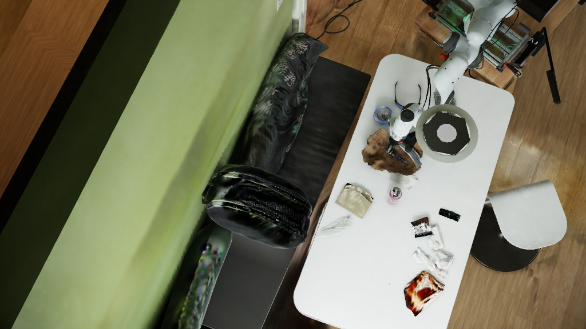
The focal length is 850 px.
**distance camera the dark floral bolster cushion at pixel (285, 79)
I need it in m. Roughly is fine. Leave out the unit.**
4.5

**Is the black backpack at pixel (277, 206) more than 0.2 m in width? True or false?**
True

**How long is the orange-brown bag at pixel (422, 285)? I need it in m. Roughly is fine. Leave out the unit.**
0.2

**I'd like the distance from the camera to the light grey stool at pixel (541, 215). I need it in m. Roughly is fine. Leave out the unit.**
4.5

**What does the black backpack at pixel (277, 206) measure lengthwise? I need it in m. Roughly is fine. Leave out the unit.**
0.6

